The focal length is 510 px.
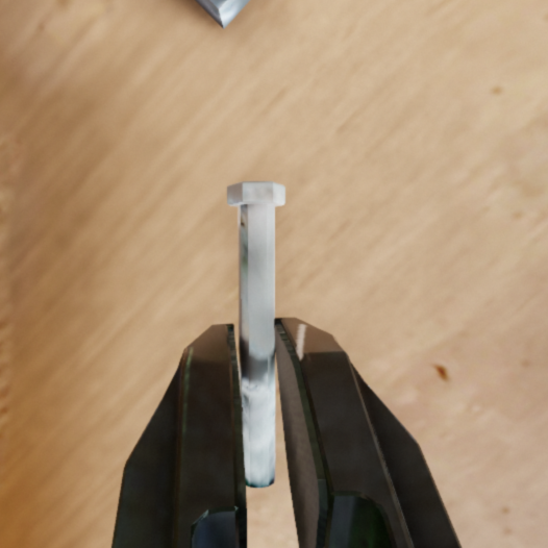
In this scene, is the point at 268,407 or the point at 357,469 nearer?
the point at 357,469

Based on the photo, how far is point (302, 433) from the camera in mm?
69

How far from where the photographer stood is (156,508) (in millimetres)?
61

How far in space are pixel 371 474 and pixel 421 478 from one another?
0.037ft

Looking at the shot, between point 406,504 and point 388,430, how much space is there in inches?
0.48

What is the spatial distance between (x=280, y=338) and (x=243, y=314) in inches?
0.51

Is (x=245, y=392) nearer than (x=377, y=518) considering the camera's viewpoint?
No

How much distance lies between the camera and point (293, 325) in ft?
0.322

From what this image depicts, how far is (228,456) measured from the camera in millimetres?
61

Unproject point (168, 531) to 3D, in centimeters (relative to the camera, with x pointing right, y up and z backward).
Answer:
(-1.3, -3.1, -5.8)

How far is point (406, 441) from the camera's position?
0.071 m

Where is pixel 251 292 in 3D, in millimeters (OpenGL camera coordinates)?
(-5, -4, -103)

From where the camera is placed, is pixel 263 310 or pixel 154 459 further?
pixel 263 310

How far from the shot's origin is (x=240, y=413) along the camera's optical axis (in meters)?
0.069

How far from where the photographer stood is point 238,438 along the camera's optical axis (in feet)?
0.212

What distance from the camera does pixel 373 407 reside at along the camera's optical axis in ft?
0.251

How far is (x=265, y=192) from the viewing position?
0.331 feet

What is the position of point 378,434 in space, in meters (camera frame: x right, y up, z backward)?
(0.015, -0.023, -0.072)
